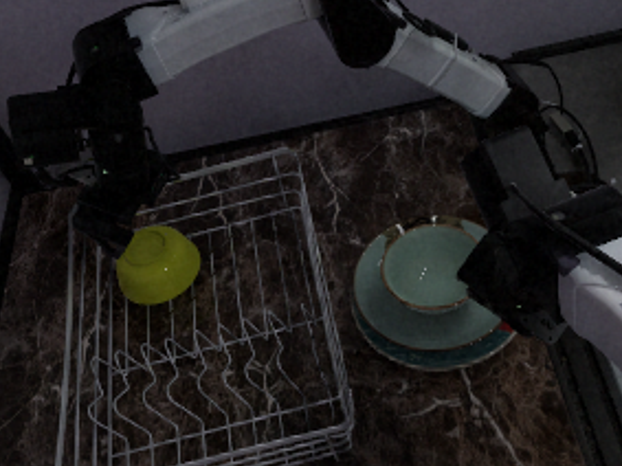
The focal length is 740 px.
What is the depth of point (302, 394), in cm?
84.3
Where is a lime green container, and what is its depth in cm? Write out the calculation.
Location: (139, 271)
Edges: (134, 302), (180, 233)
Size in pixels = sqrt((180 - 134)**2 + (302 - 233)**2) = 83 px
Physical size ~ 10.7 cm
Distance = focal length * physical size / size in pixels = 740 * 10.7 / 83 = 95.4 cm
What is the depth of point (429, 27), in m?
0.797
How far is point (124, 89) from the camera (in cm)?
69.2
